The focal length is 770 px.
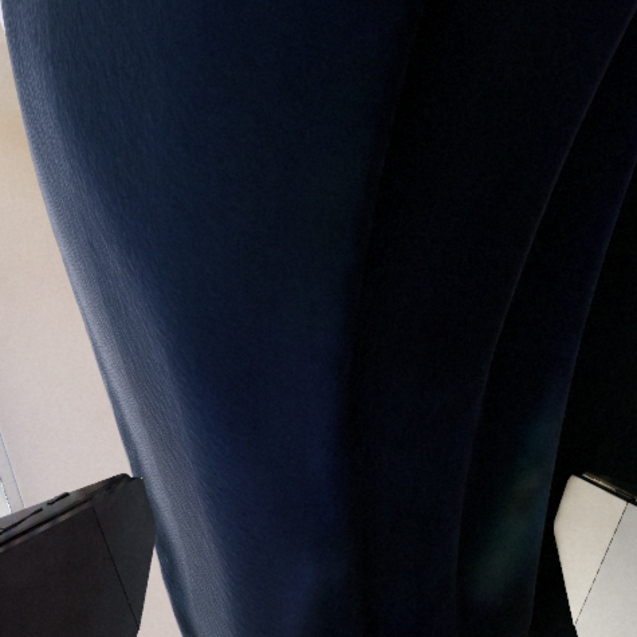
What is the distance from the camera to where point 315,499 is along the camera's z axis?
111 mm

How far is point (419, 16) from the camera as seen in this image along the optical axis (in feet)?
0.23

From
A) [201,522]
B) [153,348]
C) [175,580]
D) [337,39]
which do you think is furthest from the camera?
[175,580]

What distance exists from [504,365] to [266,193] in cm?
5.0

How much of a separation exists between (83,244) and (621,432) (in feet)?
0.32

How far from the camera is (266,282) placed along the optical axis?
0.291 ft

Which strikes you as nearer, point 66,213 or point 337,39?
point 337,39

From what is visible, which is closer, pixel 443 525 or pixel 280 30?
pixel 280 30

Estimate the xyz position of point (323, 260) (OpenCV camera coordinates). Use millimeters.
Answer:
(1, -6, 86)

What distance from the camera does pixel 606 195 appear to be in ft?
0.31

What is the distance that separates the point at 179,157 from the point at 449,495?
0.07 metres

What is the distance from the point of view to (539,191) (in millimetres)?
86

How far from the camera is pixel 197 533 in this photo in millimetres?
139

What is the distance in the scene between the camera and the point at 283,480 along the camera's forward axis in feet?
0.36

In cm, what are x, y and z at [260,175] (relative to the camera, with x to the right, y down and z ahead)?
(-0.6, -1.4, 8.1)

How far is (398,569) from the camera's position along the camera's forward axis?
0.13 m

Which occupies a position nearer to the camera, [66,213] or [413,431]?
[413,431]

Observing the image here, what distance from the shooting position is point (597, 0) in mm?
70

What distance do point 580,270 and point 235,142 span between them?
0.162 feet

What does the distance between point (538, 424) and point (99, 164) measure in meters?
0.07

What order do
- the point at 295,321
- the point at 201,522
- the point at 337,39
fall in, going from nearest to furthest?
1. the point at 337,39
2. the point at 295,321
3. the point at 201,522

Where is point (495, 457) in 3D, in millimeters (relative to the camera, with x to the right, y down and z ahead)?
(29, 23, 124)
